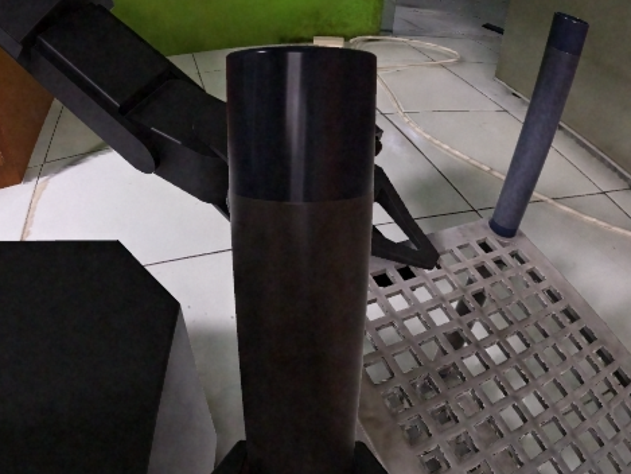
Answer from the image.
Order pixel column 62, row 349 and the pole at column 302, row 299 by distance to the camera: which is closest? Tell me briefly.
It's the pole at column 302, row 299.
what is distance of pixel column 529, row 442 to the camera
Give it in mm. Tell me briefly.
Looks like 456 mm.
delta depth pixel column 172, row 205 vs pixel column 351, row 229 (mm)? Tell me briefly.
Something like 687 mm.
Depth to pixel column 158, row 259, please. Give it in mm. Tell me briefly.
Roughly 653 mm from the viewpoint.
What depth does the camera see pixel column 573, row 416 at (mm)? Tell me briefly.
Estimated at 482 mm.
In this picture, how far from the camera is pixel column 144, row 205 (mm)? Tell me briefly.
752 mm, roughly.
